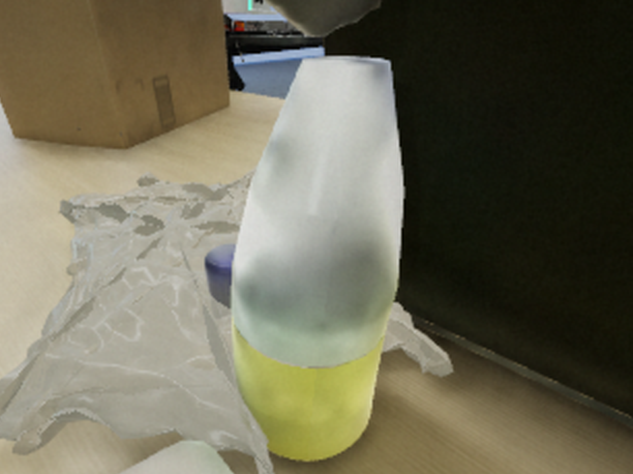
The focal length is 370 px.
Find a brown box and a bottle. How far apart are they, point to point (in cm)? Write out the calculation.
Brown box: pixel (69, 25), depth ≈ 45.3 cm
Bottle: pixel (313, 220), depth ≈ 10.3 cm
Offset in the image plane ≈ 38.2 cm
Depth offset = 45.3 − 10.3 = 35.0 cm
Straight-line distance = √(offset in the image plane² + depth offset²) = √(38.2² + 35.0²) = 51.8 cm
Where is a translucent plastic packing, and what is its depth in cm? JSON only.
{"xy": [172, 352], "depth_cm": 17.7}
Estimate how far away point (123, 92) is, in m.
0.50
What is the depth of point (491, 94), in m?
0.12
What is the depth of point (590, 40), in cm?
10.0
